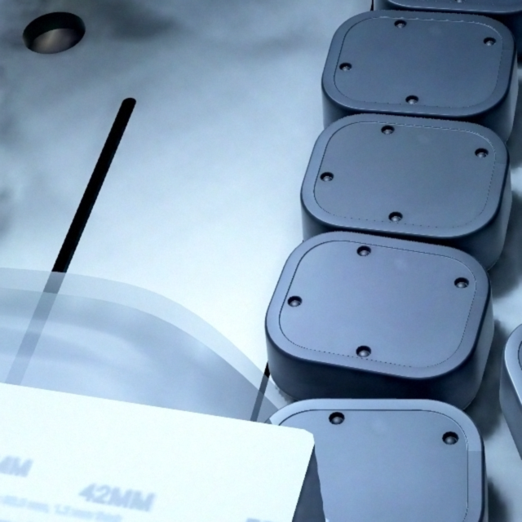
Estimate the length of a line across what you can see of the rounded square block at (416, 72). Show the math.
Actual size ≈ 6.3 cm
Edges: (324, 66), (517, 80)
Size in pixels = √((517 − 324)² + (80 − 66)²) = 194 px
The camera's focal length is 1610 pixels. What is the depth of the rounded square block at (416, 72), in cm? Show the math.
Depth = focal length × actual size ÷ size in pixels = 1610 × 6.3 ÷ 194 = 52.3 cm
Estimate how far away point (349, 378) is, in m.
0.450
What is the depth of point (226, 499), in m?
0.337
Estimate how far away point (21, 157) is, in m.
0.548
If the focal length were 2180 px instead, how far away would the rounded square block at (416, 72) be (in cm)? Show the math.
Depth = focal length × actual size ÷ size in pixels = 2180 × 6.3 ÷ 194 = 70.8 cm
